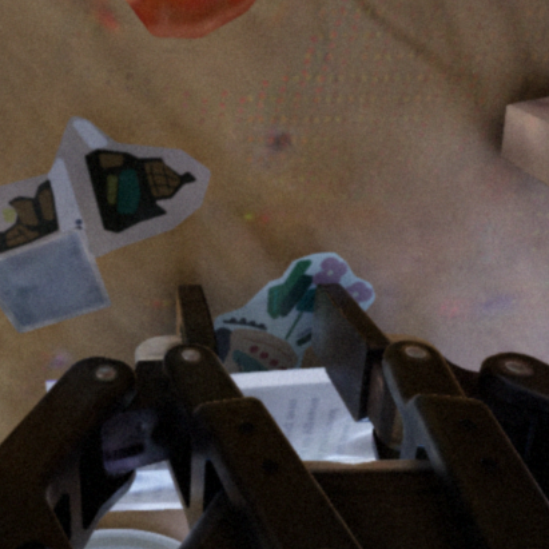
* **distance from camera to the spot at column 377, row 106:** 15.1 cm
* **distance from camera to the spot at column 211, row 111:** 14.0 cm
* **distance from camera to the spot at column 194, row 103:** 13.8 cm
* **distance from camera to the spot at column 449, row 349:** 20.5 cm
* **distance from camera to the spot at column 230, row 512:** 8.8 cm
* **distance from camera to the spot at column 140, row 213:** 15.1 cm
